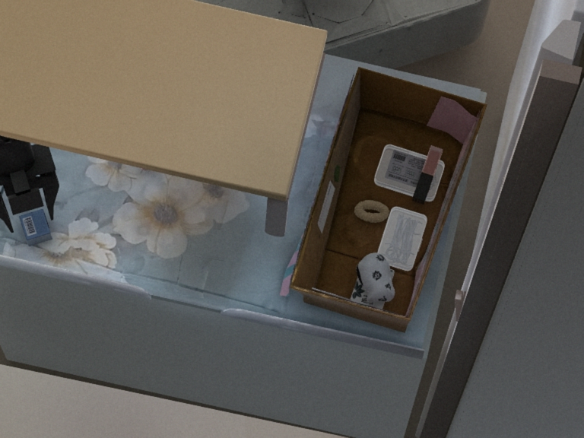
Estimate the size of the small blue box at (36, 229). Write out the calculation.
Physical size ≈ 4.6 cm
Edges: (31, 212), (40, 243)
Apparent size = sqrt((40 - 31)^2 + (243 - 212)^2) = 32 px
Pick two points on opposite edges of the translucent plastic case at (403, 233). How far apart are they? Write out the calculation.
Physical size ≈ 8.2 cm
Edges: (393, 266), (411, 210)
Apparent size = sqrt((411 - 393)^2 + (266 - 210)^2) = 59 px
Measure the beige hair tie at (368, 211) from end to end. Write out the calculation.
Physical size ≈ 4.8 cm
Edges: (354, 211), (389, 211)
Apparent size = 389 - 354 = 35 px
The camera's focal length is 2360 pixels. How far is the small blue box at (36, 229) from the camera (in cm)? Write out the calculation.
Depth = focal length * physical size / apparent size = 2360 * 4.6 / 32 = 339.2 cm
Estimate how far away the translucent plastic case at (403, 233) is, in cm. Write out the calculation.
Depth = focal length * physical size / apparent size = 2360 * 8.2 / 59 = 328.0 cm
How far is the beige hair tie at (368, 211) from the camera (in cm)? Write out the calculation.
Depth = focal length * physical size / apparent size = 2360 * 4.8 / 35 = 323.7 cm
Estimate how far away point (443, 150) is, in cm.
332.1
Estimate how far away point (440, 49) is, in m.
3.967
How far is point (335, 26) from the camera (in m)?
3.801
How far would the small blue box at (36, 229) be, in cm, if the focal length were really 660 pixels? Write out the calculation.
Depth = focal length * physical size / apparent size = 660 * 4.6 / 32 = 94.9 cm
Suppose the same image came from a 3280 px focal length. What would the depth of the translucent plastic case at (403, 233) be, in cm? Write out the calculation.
Depth = focal length * physical size / apparent size = 3280 * 8.2 / 59 = 455.9 cm
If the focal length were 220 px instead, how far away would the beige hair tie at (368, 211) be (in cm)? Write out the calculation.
Depth = focal length * physical size / apparent size = 220 * 4.8 / 35 = 30.2 cm
